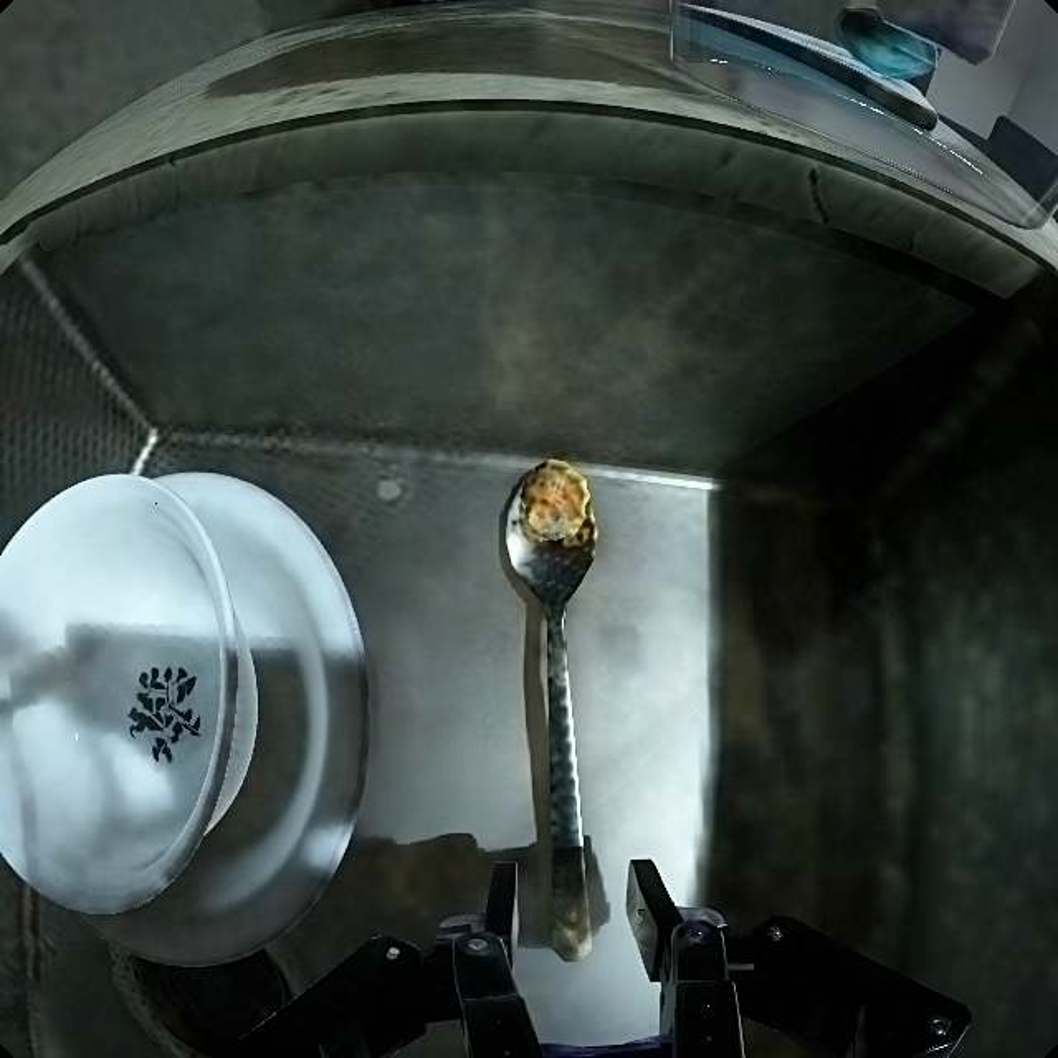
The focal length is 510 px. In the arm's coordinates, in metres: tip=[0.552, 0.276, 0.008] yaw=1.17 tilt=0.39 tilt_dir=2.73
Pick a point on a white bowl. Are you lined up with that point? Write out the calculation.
White bowl: at (96, 776)
Where the gripper would land: (569, 876)
Error right in the image ≈ -0.189 m
Error up in the image ≈ 0.011 m
Image right, in the arm's axes = (cos(yaw), sin(yaw)) = (cos(1.17), sin(1.17)) = (0.390, 0.921)
Image up, in the arm's axes = (-sin(yaw), cos(yaw)) = (-0.921, 0.390)
Move = error right × image right + error up × image up = -0.189 × (0.390, 0.921) + 0.011 × (-0.921, 0.390) = (-0.084, -0.170) m
Target = tip + move = (0.552, 0.276) + (-0.084, -0.170) = (0.468, 0.106) m
Length of the move = √((-0.084)² + (-0.170)²) = 0.190 m
Lined up (within 0.02 m)? 0.190 ≥ 0.02, so no
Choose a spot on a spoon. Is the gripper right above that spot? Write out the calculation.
Spoon: at (541, 528)
Where the gripper would land: (569, 876)
Error right in the image ≈ -0.009 m
Error up in the image ≈ 0.129 m
Image right, in the arm's axes = (cos(yaw), sin(yaw)) = (cos(1.17), sin(1.17)) = (0.390, 0.921)
Image up, in the arm's axes = (-sin(yaw), cos(yaw)) = (-0.921, 0.390)
Move = error right × image right + error up × image up = -0.009 × (0.390, 0.921) + 0.129 × (-0.921, 0.390) = (-0.122, 0.042) m
Target = tip + move = (0.552, 0.276) + (-0.122, 0.042) = (0.430, 0.318) m
Length of the move = √((-0.122)² + 0.042²) = 0.129 m
Lined up (within 0.02 m)? 0.129 ≥ 0.02, so no
